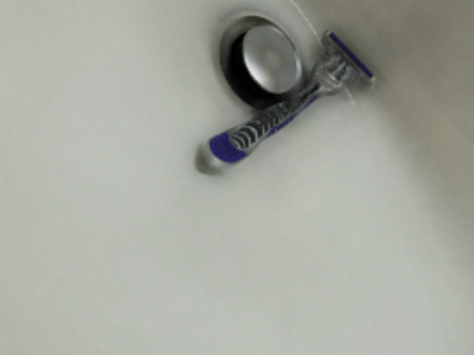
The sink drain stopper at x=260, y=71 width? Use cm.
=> Approximately 3.4 cm.
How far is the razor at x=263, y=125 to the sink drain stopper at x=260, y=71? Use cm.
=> 3.2 cm or so.
